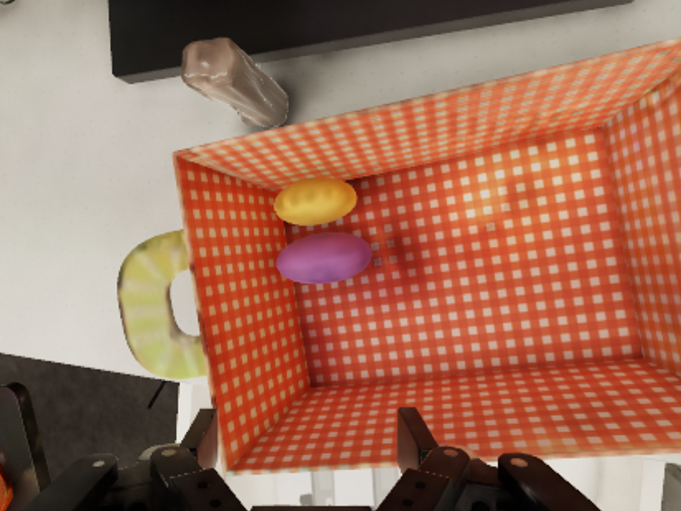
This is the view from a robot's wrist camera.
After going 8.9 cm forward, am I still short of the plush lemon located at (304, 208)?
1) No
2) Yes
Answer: 2) Yes
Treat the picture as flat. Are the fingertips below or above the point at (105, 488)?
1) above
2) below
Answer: 1) above
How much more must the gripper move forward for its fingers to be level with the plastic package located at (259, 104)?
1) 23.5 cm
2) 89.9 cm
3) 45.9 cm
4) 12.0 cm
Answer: 4) 12.0 cm
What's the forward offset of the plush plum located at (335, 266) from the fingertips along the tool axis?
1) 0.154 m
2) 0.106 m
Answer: 2) 0.106 m
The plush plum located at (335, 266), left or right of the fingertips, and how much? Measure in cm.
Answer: 1.7 cm right
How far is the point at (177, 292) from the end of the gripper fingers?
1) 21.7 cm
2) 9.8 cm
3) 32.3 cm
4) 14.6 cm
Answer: 1) 21.7 cm
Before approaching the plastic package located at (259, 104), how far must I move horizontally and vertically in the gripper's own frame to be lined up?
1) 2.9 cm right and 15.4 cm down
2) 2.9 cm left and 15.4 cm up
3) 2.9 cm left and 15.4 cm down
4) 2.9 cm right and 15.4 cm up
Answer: 2) 2.9 cm left and 15.4 cm up
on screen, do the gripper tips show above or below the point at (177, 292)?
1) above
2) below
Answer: 2) below
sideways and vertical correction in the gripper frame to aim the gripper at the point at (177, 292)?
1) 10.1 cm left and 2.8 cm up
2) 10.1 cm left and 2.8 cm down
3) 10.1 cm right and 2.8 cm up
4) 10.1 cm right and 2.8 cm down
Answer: 1) 10.1 cm left and 2.8 cm up
